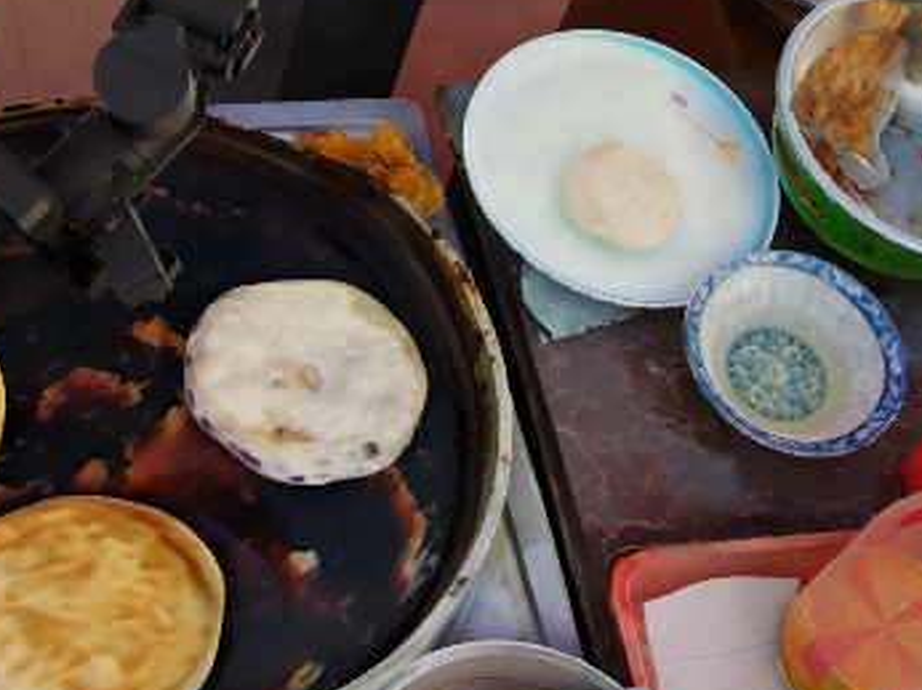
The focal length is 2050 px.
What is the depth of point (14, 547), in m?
1.34
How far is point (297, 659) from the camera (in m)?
1.36
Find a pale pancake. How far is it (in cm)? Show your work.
Location: (345, 368)
Opposite edges: (184, 382), (425, 382)
Size in pixels = 425 - 184 = 241 px
Physical size ~ 17.6 cm
Distance from the camera = focal length * physical size / size in pixels = 2050 * 17.6 / 241 = 149.7 cm
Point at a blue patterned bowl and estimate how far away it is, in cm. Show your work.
Location: (787, 347)
Opposite edges: (711, 269), (879, 436)
Size in pixels = sqrt((879 - 711)**2 + (436 - 269)**2) = 237 px
Physical size ~ 17.7 cm
Distance from the camera = focal length * physical size / size in pixels = 2050 * 17.7 / 237 = 153.1 cm
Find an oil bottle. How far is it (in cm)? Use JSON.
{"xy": [886, 598], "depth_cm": 130.5}
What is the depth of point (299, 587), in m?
1.39
